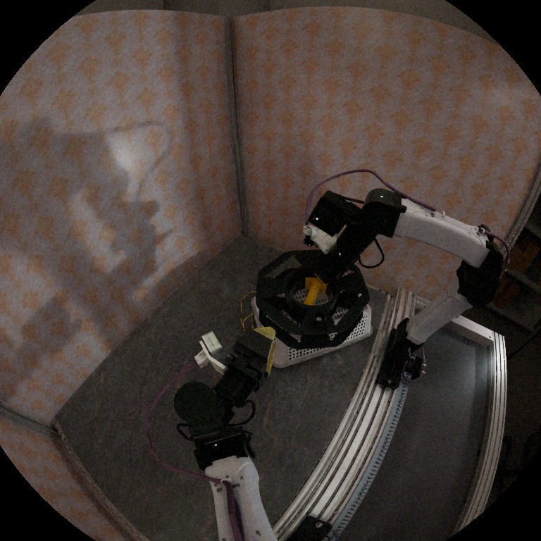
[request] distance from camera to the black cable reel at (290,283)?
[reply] roughly 21.7 inches
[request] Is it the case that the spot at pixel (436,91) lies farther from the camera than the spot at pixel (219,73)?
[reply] no
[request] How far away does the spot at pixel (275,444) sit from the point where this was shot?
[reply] roughly 16.9 inches
